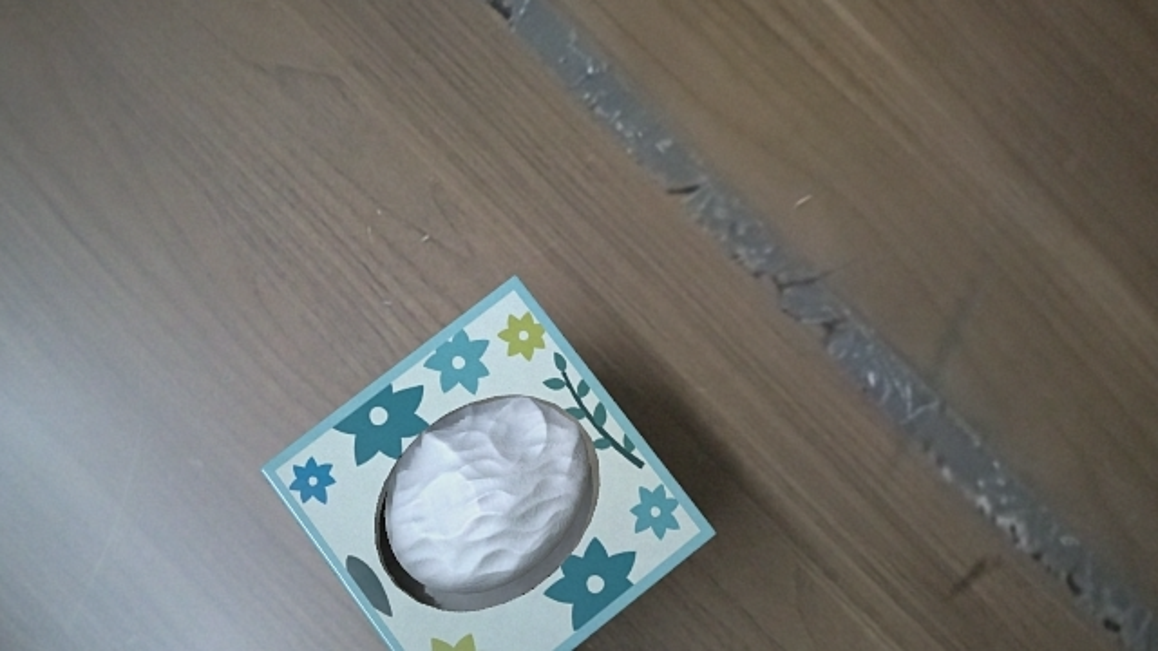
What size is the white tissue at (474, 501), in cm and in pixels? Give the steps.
True span ≈ 7.4 cm
Endpoints: (390, 544), (586, 446)
Span in the image = √((586 - 390)² + (544 - 446)²) = 219 px
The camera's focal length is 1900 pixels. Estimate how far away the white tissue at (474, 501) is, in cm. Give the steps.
Depth = focal length · true span / span in the image = 1900 · 7.4 / 219 = 64.2 cm
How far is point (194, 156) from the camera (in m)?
0.784
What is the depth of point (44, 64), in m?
0.789
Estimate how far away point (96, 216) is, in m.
0.779
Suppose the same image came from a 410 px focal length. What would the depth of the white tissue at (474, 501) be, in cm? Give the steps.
Depth = focal length · true span / span in the image = 410 · 7.4 / 219 = 13.9 cm
